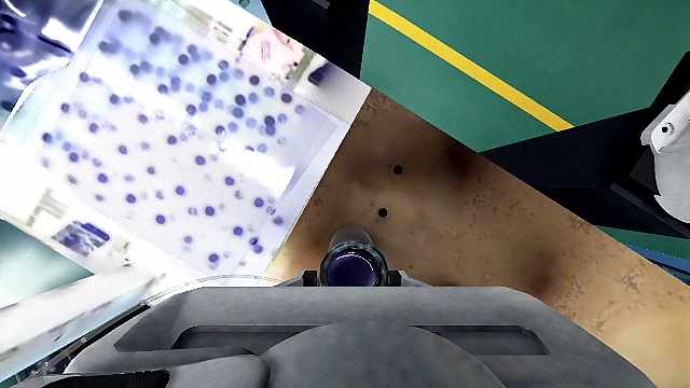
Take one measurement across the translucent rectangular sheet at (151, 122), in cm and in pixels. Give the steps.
True size: about 31.3 cm
Endpoints: (79, 80), (280, 198)
Size in the image = sqrt((280 - 79)^2 + (198 - 80)^2) = 233 px
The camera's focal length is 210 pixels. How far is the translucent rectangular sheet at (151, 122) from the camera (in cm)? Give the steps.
Depth = focal length * true size / size in the image = 210 * 31.3 / 233 = 28.2 cm
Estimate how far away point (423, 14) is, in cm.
103.8
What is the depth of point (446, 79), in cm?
104.7
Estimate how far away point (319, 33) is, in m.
0.349
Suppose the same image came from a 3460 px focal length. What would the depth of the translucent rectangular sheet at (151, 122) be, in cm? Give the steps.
Depth = focal length * true size / size in the image = 3460 * 31.3 / 233 = 464.8 cm
